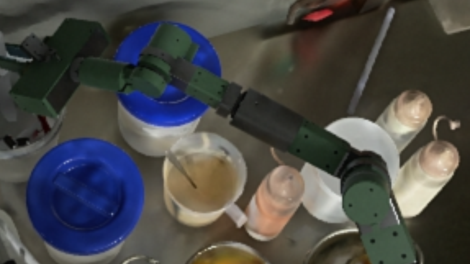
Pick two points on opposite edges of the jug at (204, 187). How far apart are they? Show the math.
True size: about 17.0 cm
Edge pixels: (204, 131), (204, 226)
Size in pixels = 226 - 131 = 95 px
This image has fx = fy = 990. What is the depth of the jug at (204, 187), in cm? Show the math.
Depth = focal length * true size / size in pixels = 990 * 17.0 / 95 = 177.2 cm
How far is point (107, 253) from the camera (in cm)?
159.3
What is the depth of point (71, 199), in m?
1.527
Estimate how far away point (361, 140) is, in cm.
177.0
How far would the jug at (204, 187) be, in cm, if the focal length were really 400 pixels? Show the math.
Depth = focal length * true size / size in pixels = 400 * 17.0 / 95 = 71.6 cm
